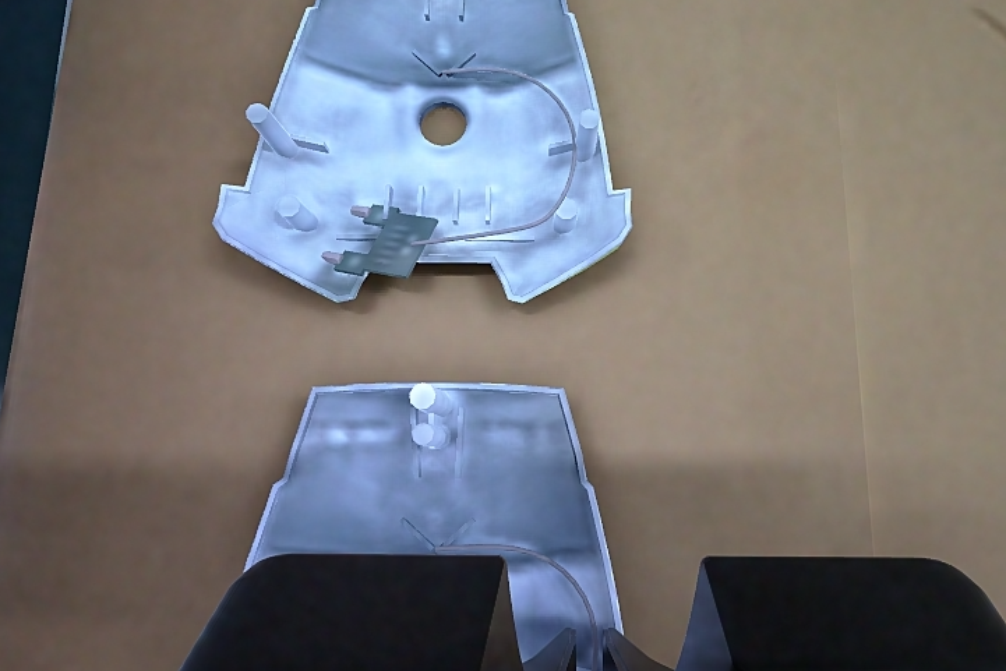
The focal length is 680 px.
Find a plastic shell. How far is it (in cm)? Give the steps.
Pixel: (394, 48)
Edge pixels: (285, 62), (630, 193)
Span in the image = sqrt((630 - 285)**2 + (193 - 62)**2) = 369 px
True span ~ 10.4 cm
Depth = focal length * true span / span in the image = 680 * 10.4 / 369 = 19.2 cm
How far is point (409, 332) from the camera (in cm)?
19.1
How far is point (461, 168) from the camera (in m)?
0.196
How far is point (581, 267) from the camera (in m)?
0.174
